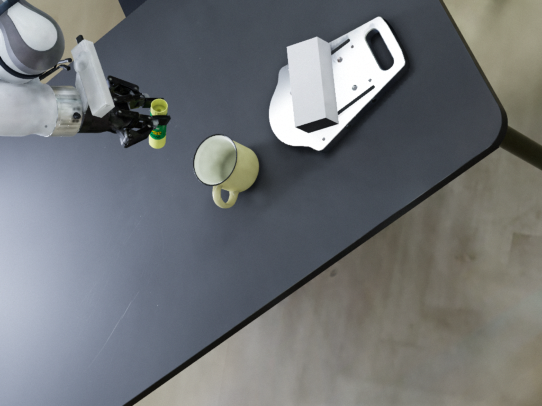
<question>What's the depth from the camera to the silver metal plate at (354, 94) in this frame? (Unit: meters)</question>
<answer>About 2.88m from the camera.</answer>
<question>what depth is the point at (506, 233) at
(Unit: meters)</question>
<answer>It's about 3.51m away.</answer>
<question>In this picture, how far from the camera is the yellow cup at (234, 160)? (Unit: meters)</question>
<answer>Its depth is about 3.01m.</answer>
